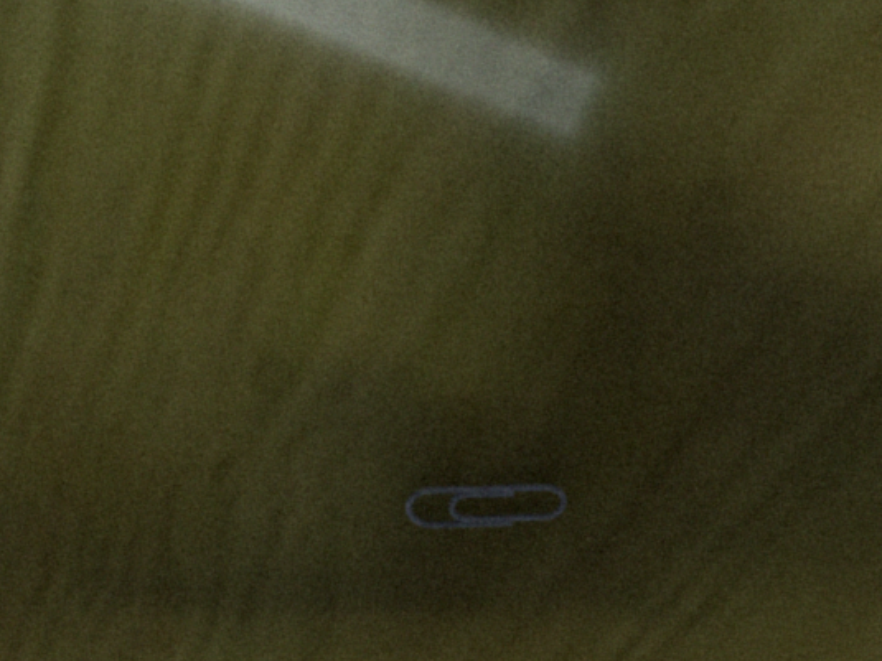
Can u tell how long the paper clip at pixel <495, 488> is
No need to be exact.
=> 3cm
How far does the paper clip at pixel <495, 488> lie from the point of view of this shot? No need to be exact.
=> 12cm
